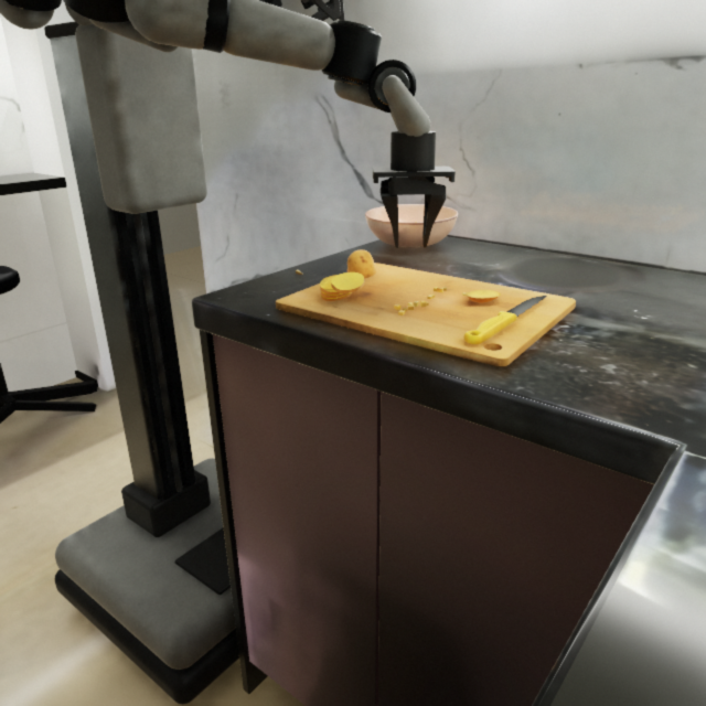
Tell me the distance between the knife seen at <512, 314> and the light brown whole potato seen at <364, 261>. In centimeters, please. Tell me briefly.
About 26.1 cm.
How far is the point at <653, 589> away from the point at <340, 40>? In centimeters, please. Tell me briefly.
Estimated: 63.3 cm.
Find the depth of the knife seen at <512, 314>. In centimeters, please. Tell me briefly.
I'd say 70.6 cm.
Give me the direct distance from the point at <638, 666> to the point at <638, 624>. In centimeters, please. Tell me briefly.
It's about 2.8 cm.
What's the z-distance of the light brown whole potato seen at <364, 261> from the camera? In centimeters, please. Tell me briefly.
Somewhere near 88.2 cm.
Work out whether the point at <575, 384> or the point at <98, 158> is the more distant one. Tell me briefly.
The point at <98, 158> is more distant.
camera to the point at <638, 666> distance pls
In centimeters, please. Tell me briefly.
I'd say 30.0 cm.
